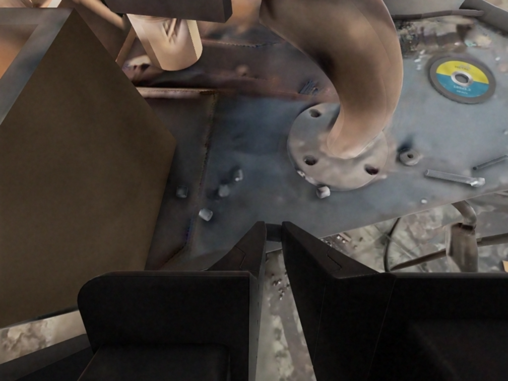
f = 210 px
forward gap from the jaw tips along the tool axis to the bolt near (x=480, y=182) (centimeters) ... 9
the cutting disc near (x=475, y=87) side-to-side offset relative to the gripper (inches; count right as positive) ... +10
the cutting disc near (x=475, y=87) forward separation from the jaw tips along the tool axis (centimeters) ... 17
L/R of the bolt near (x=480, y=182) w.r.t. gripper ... right
